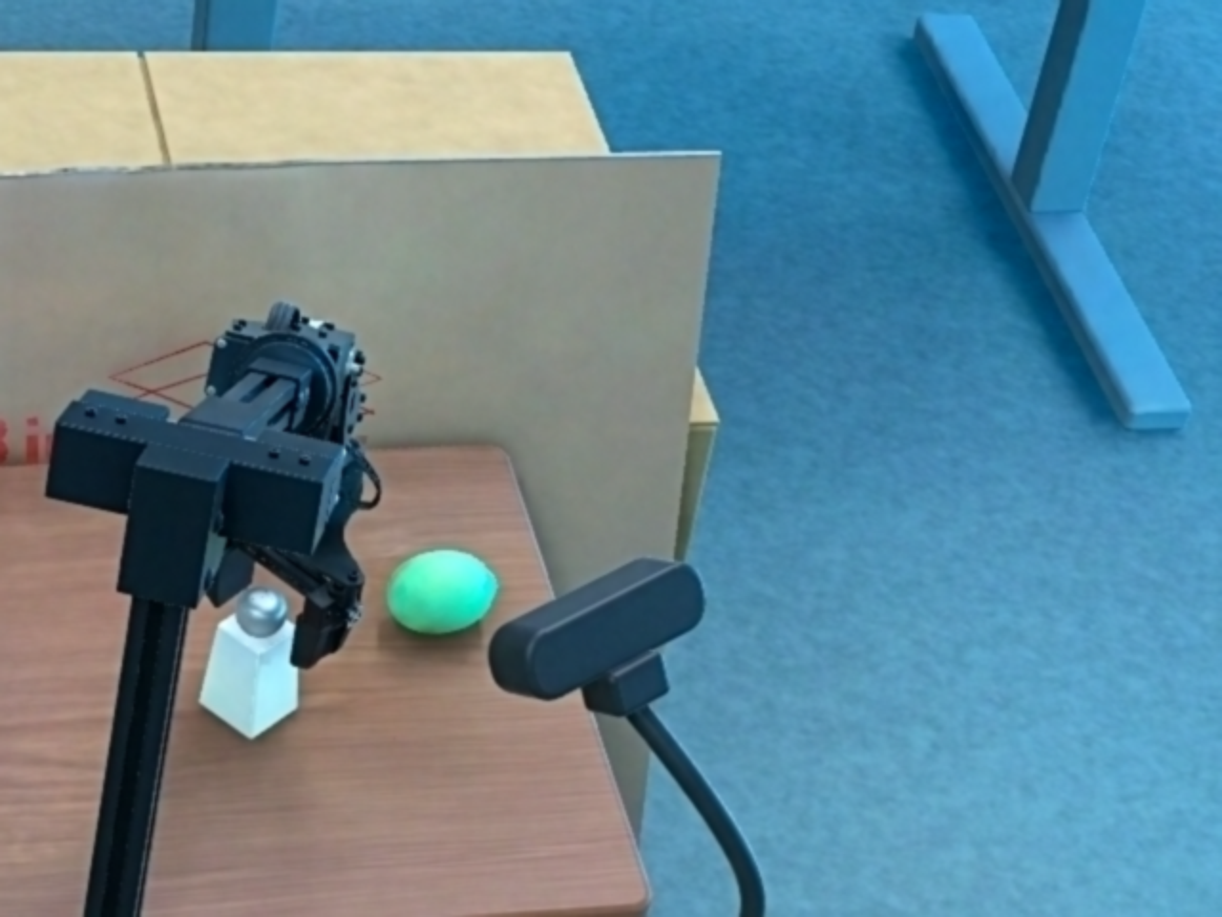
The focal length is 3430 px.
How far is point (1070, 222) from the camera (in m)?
3.362
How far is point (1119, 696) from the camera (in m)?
2.879
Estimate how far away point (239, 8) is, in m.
2.878
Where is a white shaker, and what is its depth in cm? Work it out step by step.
Position in the image: (268, 682)
Edge pixels: (212, 651), (297, 672)
Apparent size = sqrt((297 - 212)^2 + (672 - 651)^2) = 88 px
True size ≈ 4.5 cm
Depth = focal length * true size / apparent size = 3430 * 4.5 / 88 = 175.4 cm
